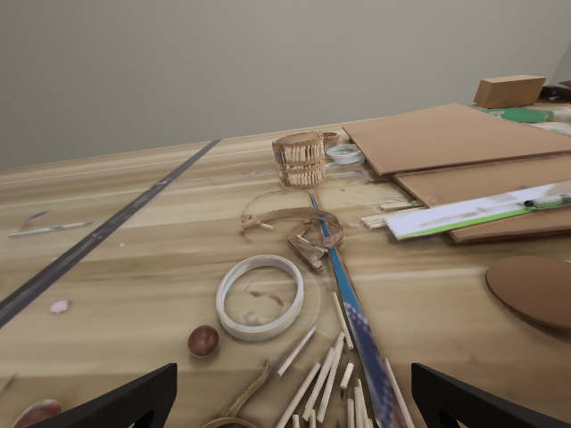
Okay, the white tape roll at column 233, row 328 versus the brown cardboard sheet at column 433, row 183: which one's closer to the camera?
The white tape roll
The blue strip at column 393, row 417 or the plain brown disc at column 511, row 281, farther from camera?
The plain brown disc
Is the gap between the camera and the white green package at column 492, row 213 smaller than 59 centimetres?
Yes
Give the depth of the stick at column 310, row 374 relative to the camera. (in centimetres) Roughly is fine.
Around 14 centimetres
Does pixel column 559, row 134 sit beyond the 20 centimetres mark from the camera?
Yes
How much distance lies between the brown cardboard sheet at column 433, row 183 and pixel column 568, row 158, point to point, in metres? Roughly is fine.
Around 0.22 metres
